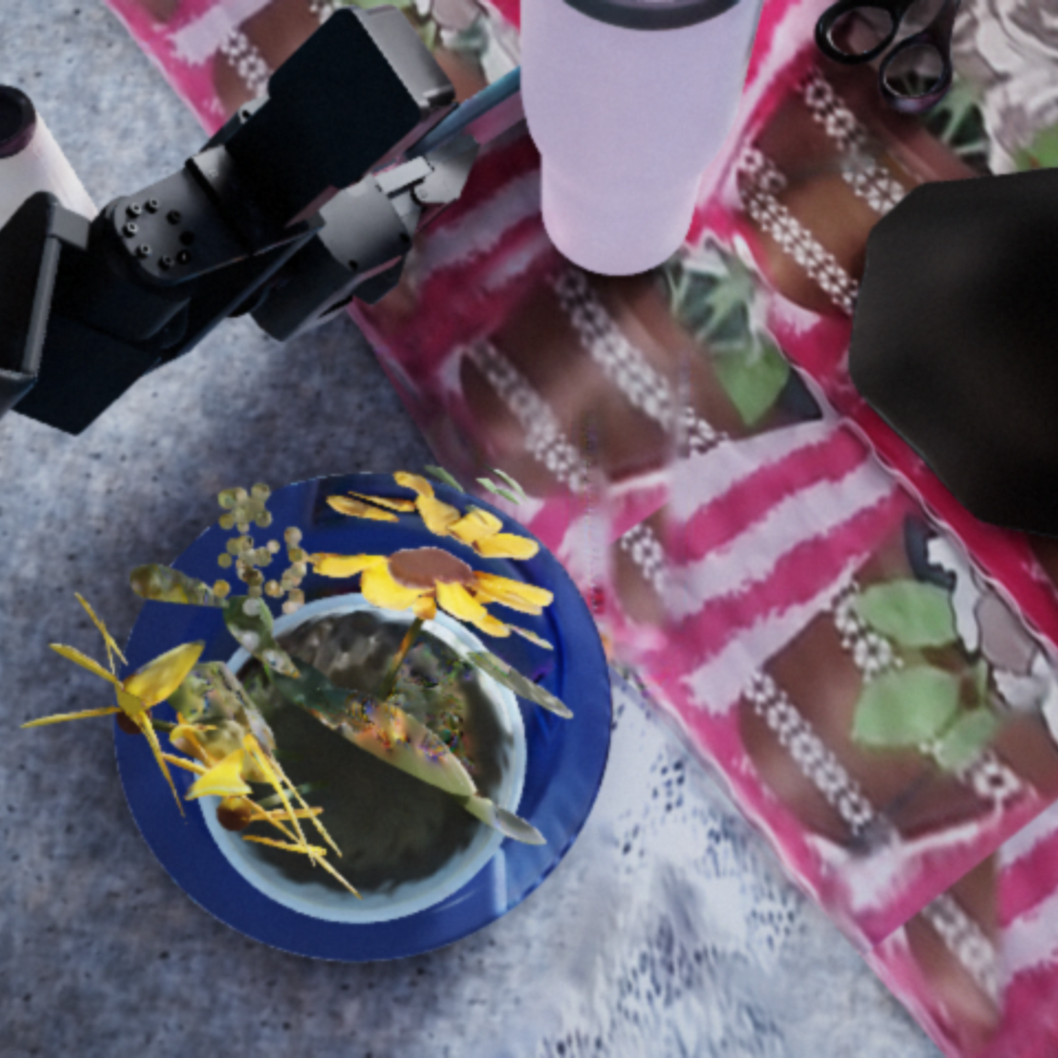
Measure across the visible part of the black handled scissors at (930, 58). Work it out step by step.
Physical size ≈ 2.9 cm
Edge pixels: (908, 36), (952, 80)
Apparent size = √((952 - 908)² + (80 - 36)²) = 62 px
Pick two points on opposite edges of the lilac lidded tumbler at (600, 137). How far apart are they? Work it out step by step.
Physical size ≈ 7.8 cm
Edge pixels: (531, 137), (727, 137)
Apparent size = 727 - 531 = 196 px
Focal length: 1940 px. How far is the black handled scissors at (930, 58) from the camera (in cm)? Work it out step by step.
Depth = focal length × physical size / apparent size = 1940 × 2.9 / 62 = 90.7 cm
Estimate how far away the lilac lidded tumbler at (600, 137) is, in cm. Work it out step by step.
Depth = focal length × physical size / apparent size = 1940 × 7.8 / 196 = 77.2 cm
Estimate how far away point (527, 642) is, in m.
0.804
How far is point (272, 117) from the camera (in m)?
0.659
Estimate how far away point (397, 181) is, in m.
0.786
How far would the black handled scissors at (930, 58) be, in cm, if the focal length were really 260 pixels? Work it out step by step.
Depth = focal length × physical size / apparent size = 260 × 2.9 / 62 = 12.2 cm
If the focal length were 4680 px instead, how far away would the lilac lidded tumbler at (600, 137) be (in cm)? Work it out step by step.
Depth = focal length × physical size / apparent size = 4680 × 7.8 / 196 = 186.2 cm
